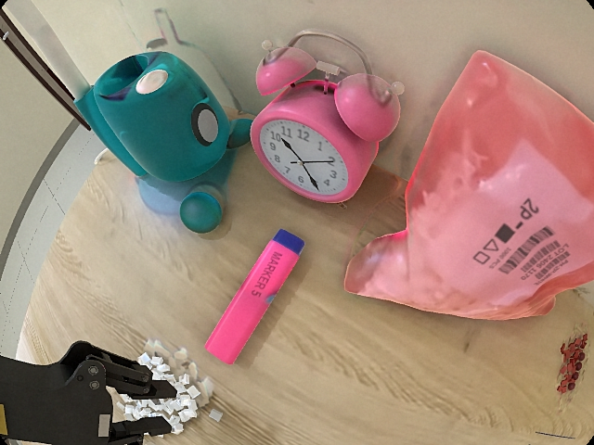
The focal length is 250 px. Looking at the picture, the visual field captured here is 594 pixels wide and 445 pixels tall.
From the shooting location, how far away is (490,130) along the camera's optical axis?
0.082 metres

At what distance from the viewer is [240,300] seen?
17.4 centimetres

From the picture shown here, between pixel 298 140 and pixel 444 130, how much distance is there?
0.086 m

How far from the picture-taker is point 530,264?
0.098m

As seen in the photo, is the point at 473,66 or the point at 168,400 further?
the point at 168,400

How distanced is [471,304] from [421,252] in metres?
0.052

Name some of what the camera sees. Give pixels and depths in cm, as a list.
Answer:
- pink highlighter [253, 304]: 17.3 cm
- teal pen holder [135, 122]: 15.1 cm
- pink alarm clock [287, 138]: 15.4 cm

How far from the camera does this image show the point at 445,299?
0.137m

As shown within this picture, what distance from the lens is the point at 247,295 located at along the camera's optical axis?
17.6 cm

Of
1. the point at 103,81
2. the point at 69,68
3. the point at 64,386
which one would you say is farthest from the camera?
the point at 103,81

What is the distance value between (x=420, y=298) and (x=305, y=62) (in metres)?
0.162

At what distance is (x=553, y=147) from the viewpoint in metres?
0.064

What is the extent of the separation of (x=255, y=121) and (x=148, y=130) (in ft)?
0.281

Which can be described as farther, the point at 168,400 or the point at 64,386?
the point at 168,400

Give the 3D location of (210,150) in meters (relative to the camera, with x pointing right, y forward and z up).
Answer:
(-0.076, 0.206, 0.063)

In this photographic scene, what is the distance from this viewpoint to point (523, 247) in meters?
0.097

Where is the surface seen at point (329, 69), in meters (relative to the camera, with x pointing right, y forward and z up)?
(0.017, 0.114, 0.080)

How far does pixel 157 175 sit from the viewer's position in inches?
8.26
